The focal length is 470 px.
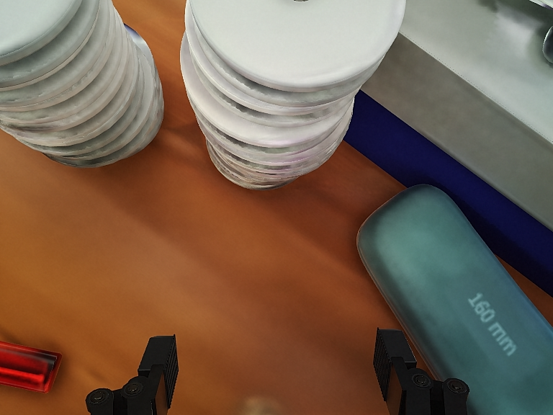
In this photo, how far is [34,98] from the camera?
160mm

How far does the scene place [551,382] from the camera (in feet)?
0.780

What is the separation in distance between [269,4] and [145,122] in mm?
103

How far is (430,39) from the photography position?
0.179 meters

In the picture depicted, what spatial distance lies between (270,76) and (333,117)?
1.70 inches

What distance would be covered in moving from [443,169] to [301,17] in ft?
0.450

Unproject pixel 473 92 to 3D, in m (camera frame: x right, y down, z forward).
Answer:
(0.076, -0.044, 0.179)

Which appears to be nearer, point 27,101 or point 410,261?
point 27,101

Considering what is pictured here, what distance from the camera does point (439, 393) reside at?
0.467ft

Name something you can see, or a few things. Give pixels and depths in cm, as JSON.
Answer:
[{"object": "red lighter", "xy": [16, 359], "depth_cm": 24.7}]

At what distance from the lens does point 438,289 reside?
0.245m

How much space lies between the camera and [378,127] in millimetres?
255

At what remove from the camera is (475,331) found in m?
0.241

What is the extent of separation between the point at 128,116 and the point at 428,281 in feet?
0.560

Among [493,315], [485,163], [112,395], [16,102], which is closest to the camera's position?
[112,395]

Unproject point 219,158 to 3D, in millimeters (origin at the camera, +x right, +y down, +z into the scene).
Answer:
(-32, -28, 264)

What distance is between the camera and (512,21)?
18.4cm

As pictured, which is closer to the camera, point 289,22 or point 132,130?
point 289,22
